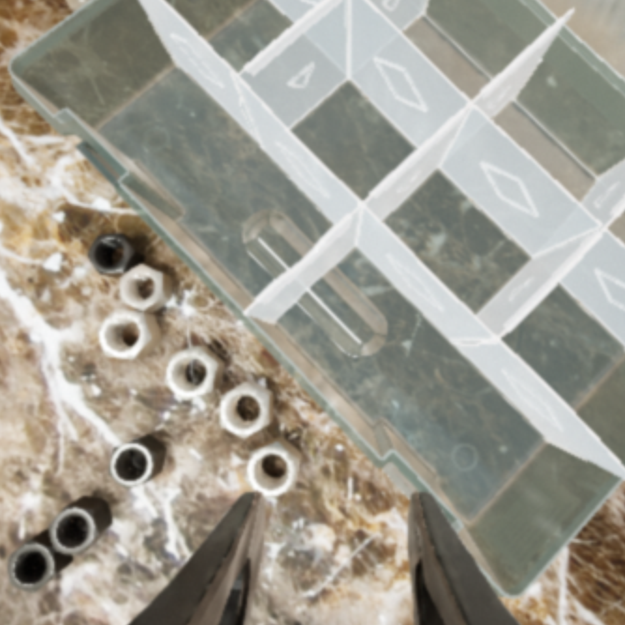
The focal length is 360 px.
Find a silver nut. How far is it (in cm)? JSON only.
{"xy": [257, 392], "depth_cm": 17.4}
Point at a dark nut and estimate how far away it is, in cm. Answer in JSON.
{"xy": [68, 530], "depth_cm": 16.9}
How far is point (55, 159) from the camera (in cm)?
19.5
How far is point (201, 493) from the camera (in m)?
0.179
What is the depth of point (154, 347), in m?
0.185
